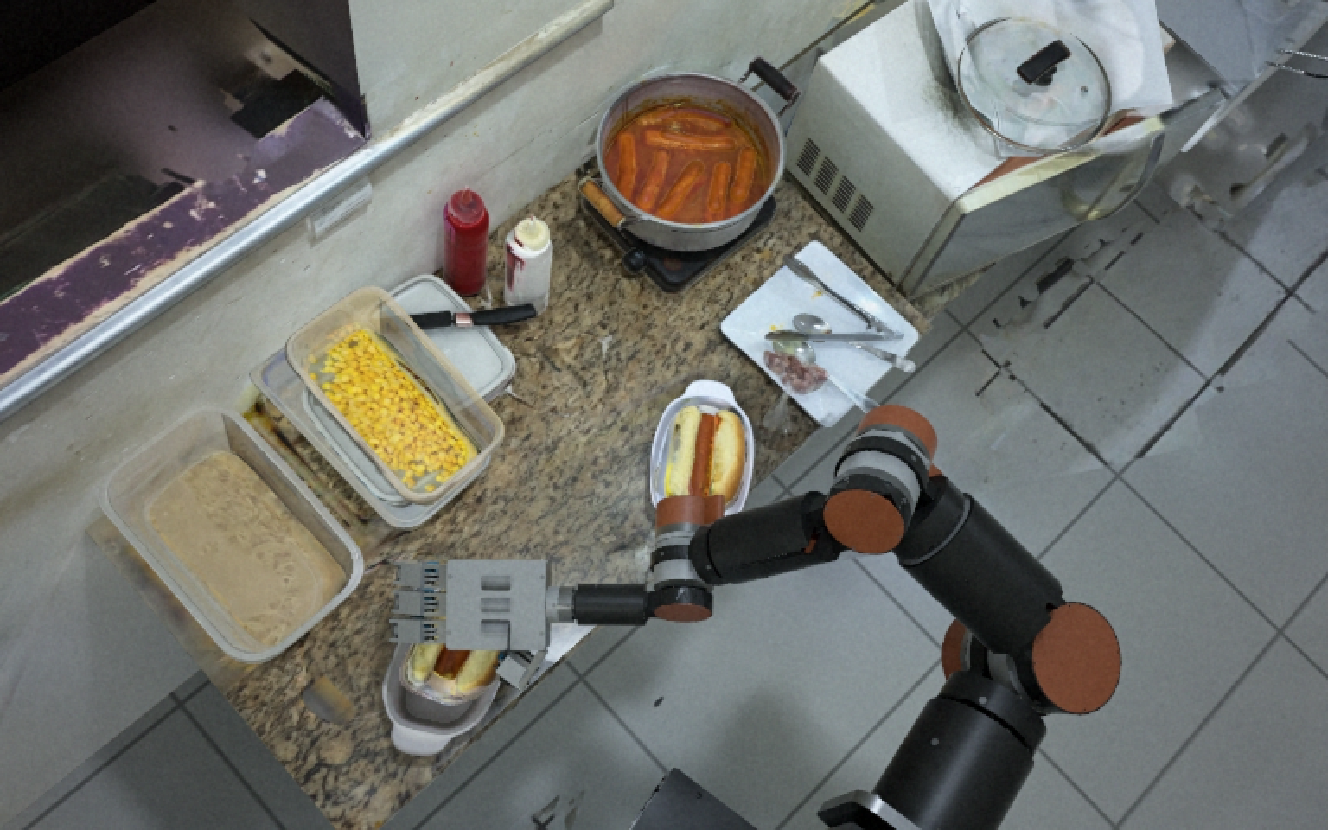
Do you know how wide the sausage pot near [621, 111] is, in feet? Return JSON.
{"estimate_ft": 0.9}
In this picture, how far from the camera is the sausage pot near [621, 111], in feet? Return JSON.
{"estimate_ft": 6.2}
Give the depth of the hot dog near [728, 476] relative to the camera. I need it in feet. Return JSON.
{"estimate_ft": 5.8}
